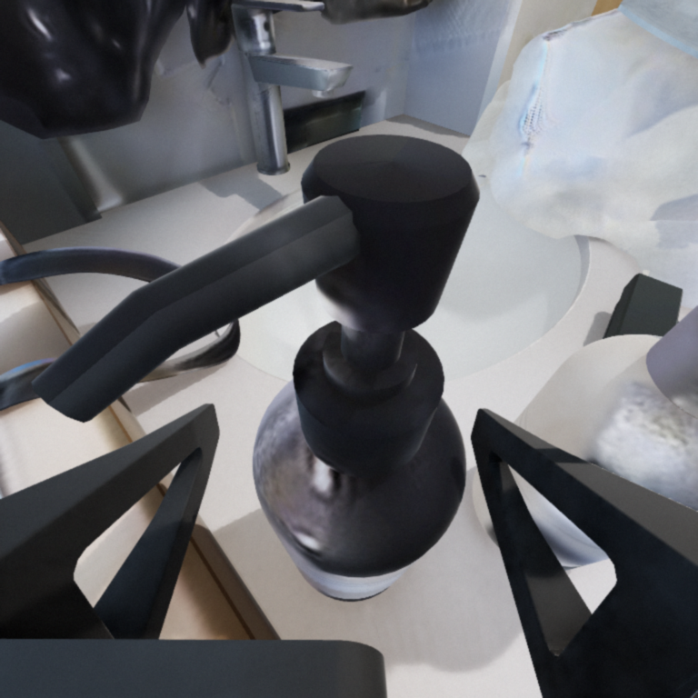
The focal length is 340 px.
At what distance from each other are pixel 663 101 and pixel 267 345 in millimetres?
456

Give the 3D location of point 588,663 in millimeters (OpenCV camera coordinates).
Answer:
(47, 62, 67)

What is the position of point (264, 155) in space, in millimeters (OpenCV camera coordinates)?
(-101, -232, 411)

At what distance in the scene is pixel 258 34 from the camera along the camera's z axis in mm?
328

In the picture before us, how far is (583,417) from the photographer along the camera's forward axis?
101mm

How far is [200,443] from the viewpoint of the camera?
0.343 feet

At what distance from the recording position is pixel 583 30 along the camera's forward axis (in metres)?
0.318

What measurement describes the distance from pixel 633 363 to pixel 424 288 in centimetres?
9.5

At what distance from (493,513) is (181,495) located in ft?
0.306

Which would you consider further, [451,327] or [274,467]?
[451,327]

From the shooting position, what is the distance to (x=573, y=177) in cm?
35.6

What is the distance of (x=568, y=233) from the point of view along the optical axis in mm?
359

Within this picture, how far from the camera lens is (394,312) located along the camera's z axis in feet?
0.144

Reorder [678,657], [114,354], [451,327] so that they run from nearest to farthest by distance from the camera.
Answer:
[114,354] → [678,657] → [451,327]

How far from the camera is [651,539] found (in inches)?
2.14

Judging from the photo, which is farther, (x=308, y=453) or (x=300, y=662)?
(x=308, y=453)

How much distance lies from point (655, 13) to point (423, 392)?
0.466m
